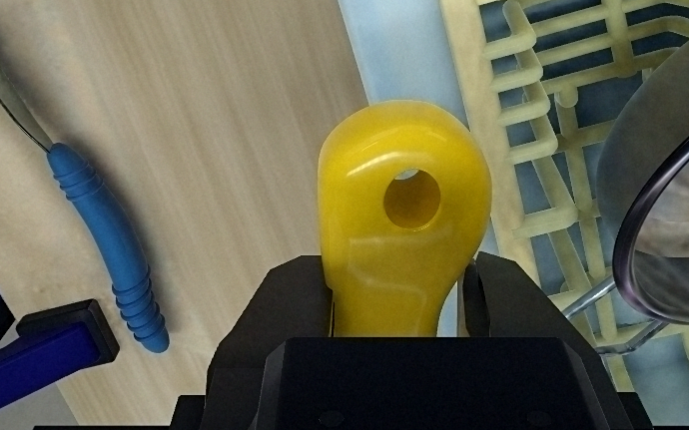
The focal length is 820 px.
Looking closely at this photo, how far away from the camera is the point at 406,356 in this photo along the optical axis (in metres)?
0.073

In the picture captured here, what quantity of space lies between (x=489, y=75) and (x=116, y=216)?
15.5cm

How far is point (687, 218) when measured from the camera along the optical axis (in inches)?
9.23

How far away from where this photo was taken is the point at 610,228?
0.679ft

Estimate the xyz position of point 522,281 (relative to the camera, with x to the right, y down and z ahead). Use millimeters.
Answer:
(28, 11, 130)

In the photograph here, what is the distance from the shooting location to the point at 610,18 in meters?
0.219

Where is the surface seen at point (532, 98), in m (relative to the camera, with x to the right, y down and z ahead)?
(0.045, -0.028, 0.195)

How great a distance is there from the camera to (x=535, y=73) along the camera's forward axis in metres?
0.187

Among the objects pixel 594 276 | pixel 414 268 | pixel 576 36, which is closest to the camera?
pixel 414 268

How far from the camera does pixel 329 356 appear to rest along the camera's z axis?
0.073 m

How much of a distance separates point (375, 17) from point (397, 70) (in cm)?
1.3

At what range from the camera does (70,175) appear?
27.9cm

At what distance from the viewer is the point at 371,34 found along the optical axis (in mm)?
190

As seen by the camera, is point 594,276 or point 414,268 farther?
point 594,276

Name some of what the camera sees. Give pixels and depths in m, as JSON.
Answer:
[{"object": "knife", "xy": [417, 237], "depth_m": 0.123}, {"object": "blue handled fork", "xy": [89, 200], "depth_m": 0.283}, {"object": "yellow dish rack", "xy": [475, 67], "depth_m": 0.186}]

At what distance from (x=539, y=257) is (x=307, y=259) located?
14.7 cm

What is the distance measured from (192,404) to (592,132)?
0.172m

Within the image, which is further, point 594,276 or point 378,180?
point 594,276
